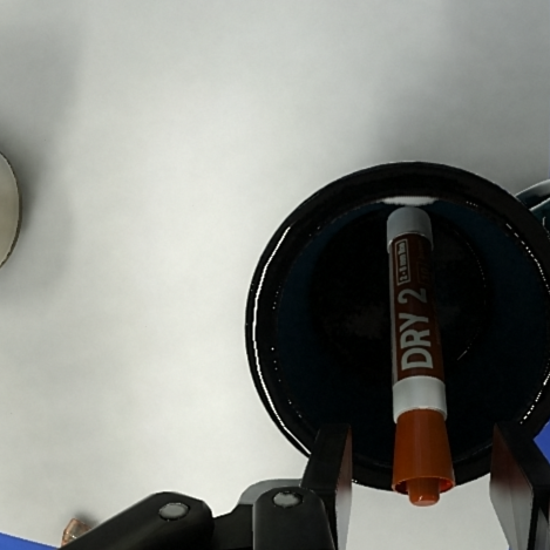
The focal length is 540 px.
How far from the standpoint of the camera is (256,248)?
25.3 centimetres

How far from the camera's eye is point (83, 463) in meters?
0.286

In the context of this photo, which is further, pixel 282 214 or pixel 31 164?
pixel 31 164

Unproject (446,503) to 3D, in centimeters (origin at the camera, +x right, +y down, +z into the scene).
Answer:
(8.6, 12.0, 25.1)

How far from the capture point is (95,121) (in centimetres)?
26.1

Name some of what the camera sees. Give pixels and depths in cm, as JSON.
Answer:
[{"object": "marker", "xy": [415, 230], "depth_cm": 20.2}]

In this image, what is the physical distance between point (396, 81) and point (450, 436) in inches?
6.24

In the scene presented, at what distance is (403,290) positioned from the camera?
185 millimetres

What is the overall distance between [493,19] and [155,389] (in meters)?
0.249

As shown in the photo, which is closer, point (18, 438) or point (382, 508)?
point (382, 508)

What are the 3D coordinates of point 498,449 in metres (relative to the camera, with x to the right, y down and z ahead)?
(0.051, 0.041, 0.112)

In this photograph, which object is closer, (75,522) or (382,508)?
(382,508)

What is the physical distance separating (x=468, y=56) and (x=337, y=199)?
130 mm

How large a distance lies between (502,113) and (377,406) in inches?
5.71

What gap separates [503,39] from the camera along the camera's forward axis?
22.1 cm

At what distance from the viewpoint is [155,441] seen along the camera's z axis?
275mm

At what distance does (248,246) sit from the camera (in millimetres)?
254

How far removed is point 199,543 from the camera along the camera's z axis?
79 mm
